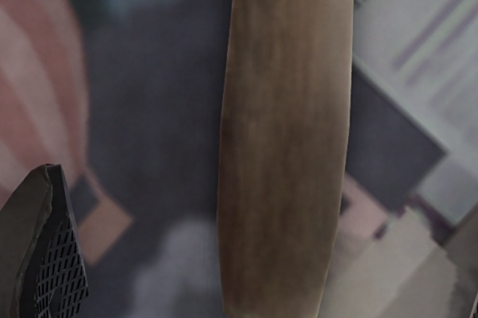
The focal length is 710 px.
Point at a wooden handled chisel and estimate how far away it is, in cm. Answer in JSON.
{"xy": [273, 283], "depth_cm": 13.4}
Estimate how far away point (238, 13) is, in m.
0.135
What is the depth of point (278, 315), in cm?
13.6
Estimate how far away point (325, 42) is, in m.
0.131
